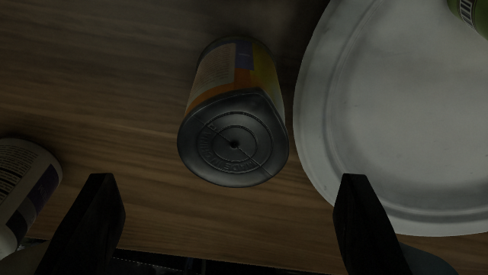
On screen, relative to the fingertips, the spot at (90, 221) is lower.
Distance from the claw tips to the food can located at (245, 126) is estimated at 2.0 centimeters.
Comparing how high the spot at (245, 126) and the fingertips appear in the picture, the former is higher.
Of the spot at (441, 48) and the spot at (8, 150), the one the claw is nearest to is the spot at (441, 48).
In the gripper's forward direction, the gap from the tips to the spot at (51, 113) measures 8.1 centimeters.
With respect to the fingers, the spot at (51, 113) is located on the left.
